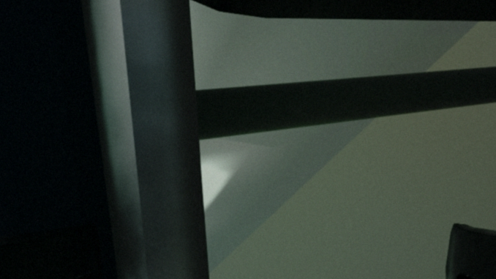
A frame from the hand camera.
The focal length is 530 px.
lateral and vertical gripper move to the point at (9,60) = Left: 7.2 cm / up: 3.4 cm.
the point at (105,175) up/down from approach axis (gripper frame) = Up: 1.4 cm.
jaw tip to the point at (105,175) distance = 4.0 cm.
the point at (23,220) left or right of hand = Left.
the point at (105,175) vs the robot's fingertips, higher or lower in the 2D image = Higher.
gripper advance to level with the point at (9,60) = 4.9 cm.
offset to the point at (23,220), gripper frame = Left: 8.2 cm / down: 2.2 cm / forward: 6.4 cm.
